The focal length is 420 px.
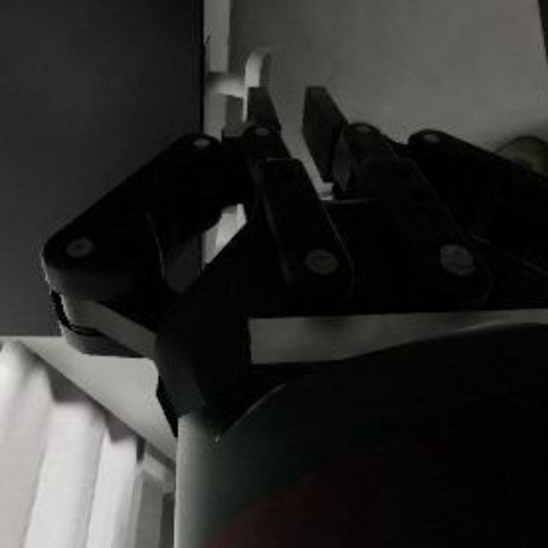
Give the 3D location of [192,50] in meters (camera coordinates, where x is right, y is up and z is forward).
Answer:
(-0.041, 0.115, 0.189)

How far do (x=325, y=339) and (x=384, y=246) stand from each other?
28 mm

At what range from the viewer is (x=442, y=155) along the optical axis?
119mm

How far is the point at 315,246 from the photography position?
8.2 centimetres

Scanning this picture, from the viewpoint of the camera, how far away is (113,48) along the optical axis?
18.3 centimetres

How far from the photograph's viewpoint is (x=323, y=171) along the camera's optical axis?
14.4 centimetres

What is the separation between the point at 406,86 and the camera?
0.43 m

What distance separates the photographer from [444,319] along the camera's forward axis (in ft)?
0.26

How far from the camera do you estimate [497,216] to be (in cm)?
12.2

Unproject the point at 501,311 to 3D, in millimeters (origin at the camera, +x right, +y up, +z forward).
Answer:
(37, -3, 82)

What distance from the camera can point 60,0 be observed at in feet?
0.53

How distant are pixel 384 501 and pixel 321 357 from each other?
0.108 feet

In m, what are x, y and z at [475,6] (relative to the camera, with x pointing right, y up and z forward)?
(0.199, 0.263, 0.379)

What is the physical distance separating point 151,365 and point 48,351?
166 mm

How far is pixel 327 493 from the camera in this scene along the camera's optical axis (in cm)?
4.2
